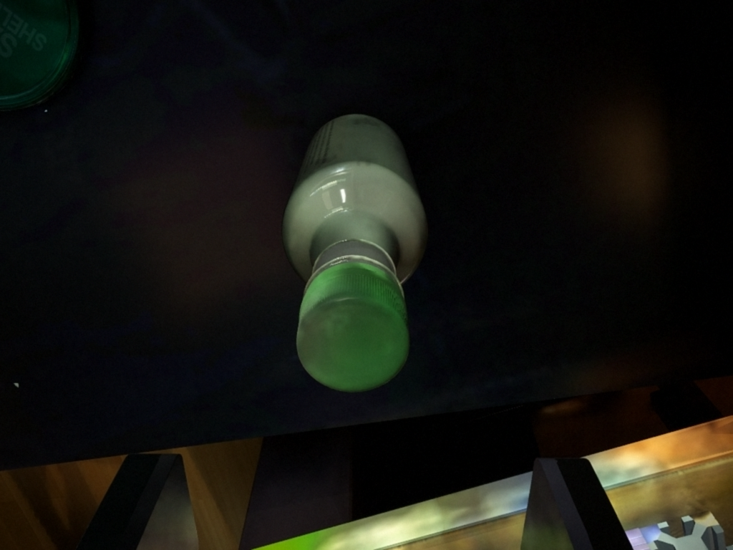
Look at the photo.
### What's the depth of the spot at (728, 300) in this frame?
Roughly 0.310 meters from the viewpoint.

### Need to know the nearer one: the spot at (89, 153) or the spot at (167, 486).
The nearer one is the spot at (167, 486).

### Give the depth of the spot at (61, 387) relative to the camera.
0.329 meters.

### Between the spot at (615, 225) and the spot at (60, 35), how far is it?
approx 0.272 meters

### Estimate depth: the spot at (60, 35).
I'd estimate 0.246 meters.

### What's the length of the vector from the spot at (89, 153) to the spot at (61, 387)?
About 0.140 meters.

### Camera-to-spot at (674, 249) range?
Maybe 0.298 meters.

